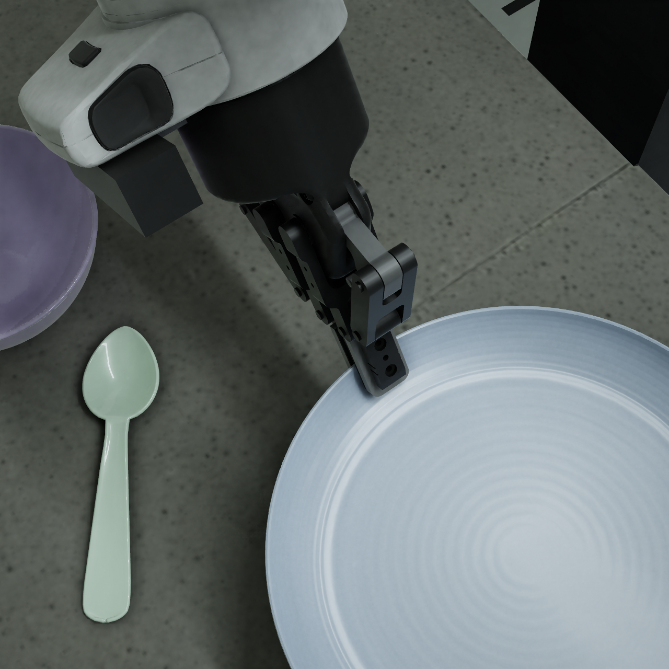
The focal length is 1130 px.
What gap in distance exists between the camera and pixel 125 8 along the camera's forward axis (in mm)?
405

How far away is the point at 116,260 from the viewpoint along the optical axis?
2.137 ft

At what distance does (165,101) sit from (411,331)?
185mm

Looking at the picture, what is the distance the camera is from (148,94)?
0.404 m

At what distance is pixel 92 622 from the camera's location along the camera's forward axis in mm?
564

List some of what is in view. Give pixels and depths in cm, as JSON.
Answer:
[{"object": "light green spoon", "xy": [131, 389], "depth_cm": 61.3}]

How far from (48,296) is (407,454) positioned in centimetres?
22.5

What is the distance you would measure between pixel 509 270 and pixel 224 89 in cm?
27.7

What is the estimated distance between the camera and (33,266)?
64.2cm

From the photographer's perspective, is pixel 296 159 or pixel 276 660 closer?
pixel 296 159

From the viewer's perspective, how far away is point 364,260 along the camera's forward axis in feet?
1.490

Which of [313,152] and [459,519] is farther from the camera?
[459,519]

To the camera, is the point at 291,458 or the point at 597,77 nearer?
the point at 291,458

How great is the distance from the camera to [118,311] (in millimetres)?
638

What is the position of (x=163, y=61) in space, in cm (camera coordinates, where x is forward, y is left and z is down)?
(40.1, 6.1, -9.7)

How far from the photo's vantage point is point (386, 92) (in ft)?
2.292

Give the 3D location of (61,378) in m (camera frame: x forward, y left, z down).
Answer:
(0.621, 0.150, 0.024)
